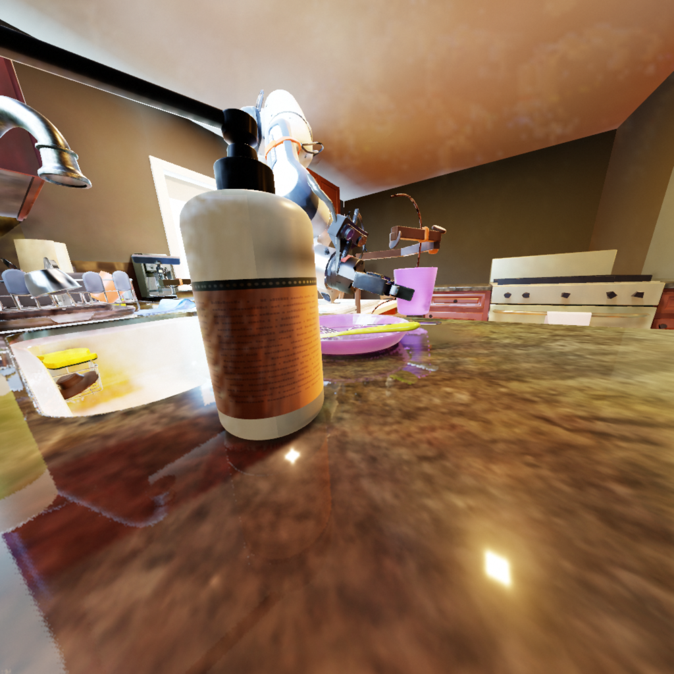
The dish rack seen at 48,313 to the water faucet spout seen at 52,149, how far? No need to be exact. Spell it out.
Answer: Ninety-six centimetres
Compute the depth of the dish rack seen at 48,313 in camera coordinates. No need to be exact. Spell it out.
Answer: Seventy-eight centimetres
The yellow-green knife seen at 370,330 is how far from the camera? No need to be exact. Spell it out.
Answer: Twenty-six centimetres
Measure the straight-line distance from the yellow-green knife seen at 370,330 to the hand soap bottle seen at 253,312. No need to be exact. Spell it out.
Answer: Eighteen centimetres
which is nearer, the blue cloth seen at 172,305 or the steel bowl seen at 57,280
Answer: The steel bowl
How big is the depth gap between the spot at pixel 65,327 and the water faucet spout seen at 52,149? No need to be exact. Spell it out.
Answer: Thirty-seven centimetres
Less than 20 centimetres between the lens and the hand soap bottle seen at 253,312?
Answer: Yep
